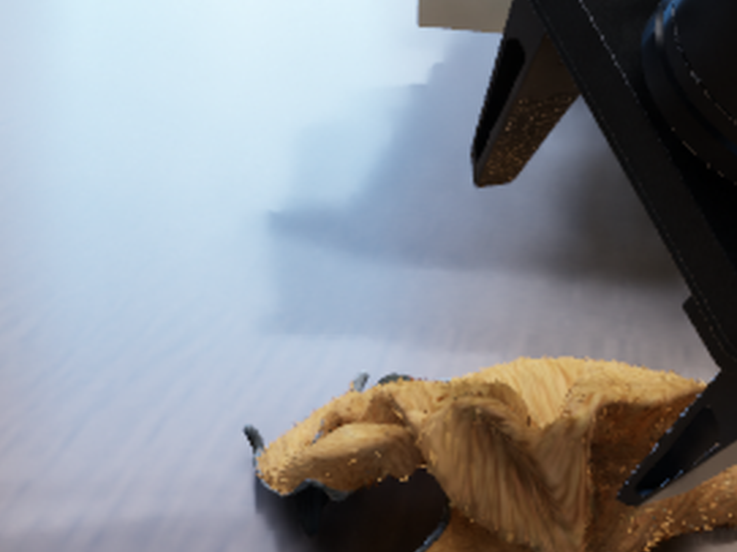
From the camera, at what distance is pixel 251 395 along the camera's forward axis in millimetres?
561

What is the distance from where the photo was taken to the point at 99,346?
596mm

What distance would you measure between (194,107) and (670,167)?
593mm

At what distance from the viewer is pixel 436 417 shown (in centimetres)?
42.9

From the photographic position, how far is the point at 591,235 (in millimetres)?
735

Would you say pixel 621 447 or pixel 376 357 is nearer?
pixel 621 447

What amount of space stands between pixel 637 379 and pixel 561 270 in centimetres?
23.5

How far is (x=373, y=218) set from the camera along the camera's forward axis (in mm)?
745

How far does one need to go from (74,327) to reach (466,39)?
1.845ft

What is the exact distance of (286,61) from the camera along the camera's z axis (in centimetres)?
103.0

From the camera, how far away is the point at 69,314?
624 mm

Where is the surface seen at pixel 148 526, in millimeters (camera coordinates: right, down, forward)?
(-63, 72, 475)

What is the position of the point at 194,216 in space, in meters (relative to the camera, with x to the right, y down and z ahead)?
(-0.077, -0.026, 0.738)

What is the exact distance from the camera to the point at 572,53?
371 millimetres

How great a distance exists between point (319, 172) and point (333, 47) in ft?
0.92

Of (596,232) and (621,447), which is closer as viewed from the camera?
(621,447)
